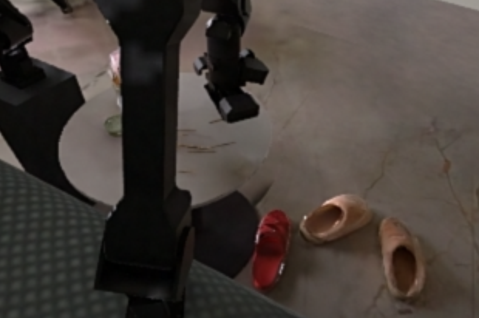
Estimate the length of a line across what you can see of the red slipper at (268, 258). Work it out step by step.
Actual size: about 24.0 cm
Endpoints: (262, 290), (278, 210)
Size in the image = sqrt((278 - 262)^2 + (290 - 210)^2) = 82 px
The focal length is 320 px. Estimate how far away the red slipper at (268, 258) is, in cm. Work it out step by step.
Depth = focal length * actual size / size in the image = 320 * 24.0 / 82 = 93.7 cm
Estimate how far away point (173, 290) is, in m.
0.32
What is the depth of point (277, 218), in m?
0.95
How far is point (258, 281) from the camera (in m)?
0.83
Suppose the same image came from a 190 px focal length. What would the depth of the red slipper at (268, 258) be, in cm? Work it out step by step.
Depth = focal length * actual size / size in the image = 190 * 24.0 / 82 = 55.6 cm
